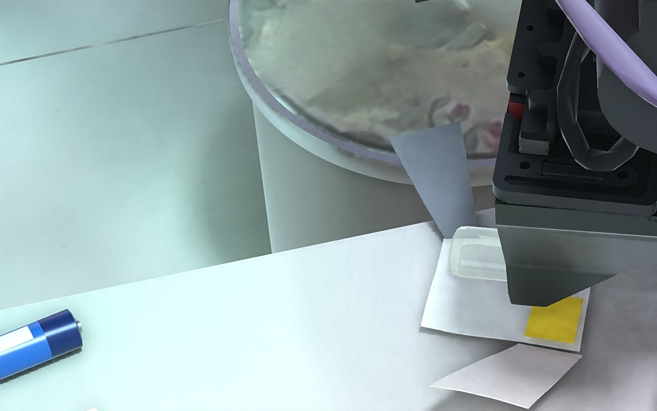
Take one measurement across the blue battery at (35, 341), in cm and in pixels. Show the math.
Real span ≈ 1.4 cm
Edges: (29, 324), (44, 362)
Span in pixels = sqrt((44 - 29)^2 + (362 - 324)^2) = 41 px
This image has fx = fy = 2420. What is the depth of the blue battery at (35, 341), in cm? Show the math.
Distance from the camera = focal length * real span / span in pixels = 2420 * 1.4 / 41 = 82.6 cm
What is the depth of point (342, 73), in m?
1.302
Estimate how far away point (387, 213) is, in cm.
129.9
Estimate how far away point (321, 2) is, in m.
1.340
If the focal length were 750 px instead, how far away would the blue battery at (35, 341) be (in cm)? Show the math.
Distance from the camera = focal length * real span / span in pixels = 750 * 1.4 / 41 = 25.6 cm
